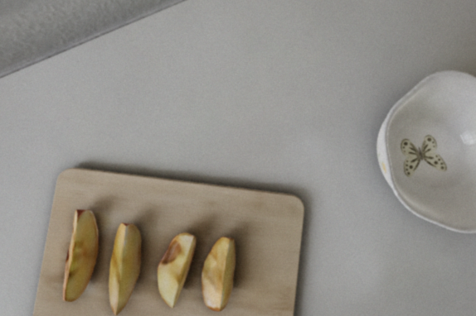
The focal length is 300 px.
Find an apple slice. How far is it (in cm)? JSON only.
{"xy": [213, 278], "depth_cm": 24.9}
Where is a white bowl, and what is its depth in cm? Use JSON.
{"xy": [442, 141], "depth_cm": 28.1}
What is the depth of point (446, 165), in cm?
27.8
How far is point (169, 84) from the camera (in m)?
0.285
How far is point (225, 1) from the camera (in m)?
0.294
